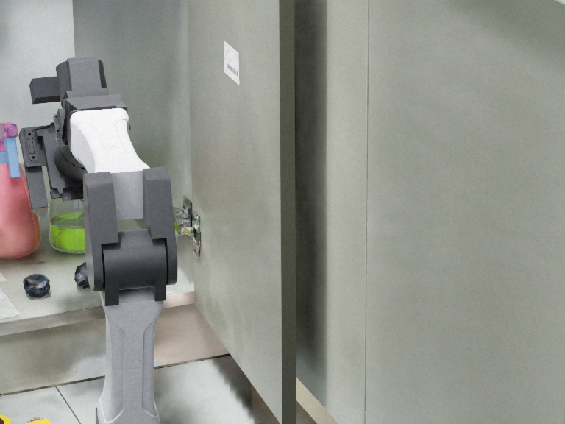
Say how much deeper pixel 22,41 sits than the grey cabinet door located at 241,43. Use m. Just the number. 0.74
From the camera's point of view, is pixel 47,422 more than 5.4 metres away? no
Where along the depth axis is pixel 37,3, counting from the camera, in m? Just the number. 3.14
